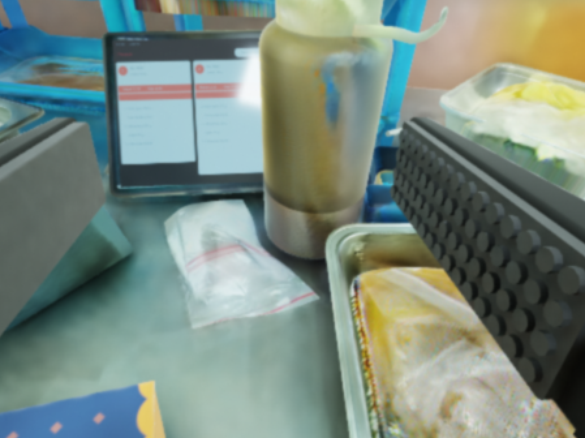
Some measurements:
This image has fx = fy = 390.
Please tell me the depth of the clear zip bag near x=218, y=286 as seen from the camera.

about 30 centimeters

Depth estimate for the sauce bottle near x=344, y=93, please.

about 23 centimeters

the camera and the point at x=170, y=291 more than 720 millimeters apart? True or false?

false

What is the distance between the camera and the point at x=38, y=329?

about 28 centimeters

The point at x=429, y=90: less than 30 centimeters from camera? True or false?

false

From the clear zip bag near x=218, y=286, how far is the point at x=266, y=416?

about 10 centimeters

